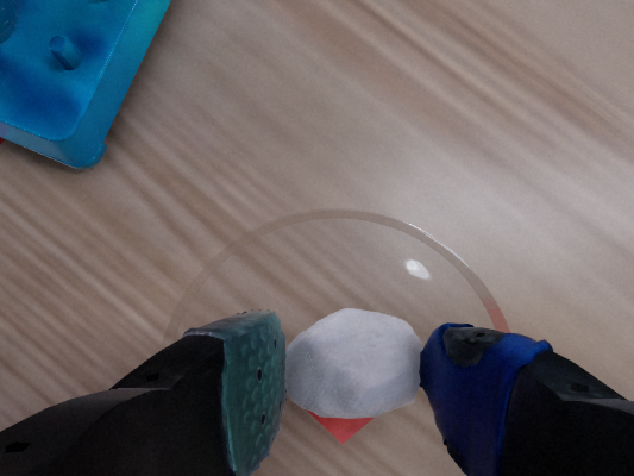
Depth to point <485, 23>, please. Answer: approx. 0.177 m
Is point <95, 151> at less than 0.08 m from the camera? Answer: no
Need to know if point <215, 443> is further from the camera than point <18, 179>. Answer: no
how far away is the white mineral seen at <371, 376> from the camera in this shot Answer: approx. 0.109 m
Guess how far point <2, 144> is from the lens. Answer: approx. 0.173 m
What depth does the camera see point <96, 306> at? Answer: approx. 0.166 m
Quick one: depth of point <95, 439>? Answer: approx. 0.061 m
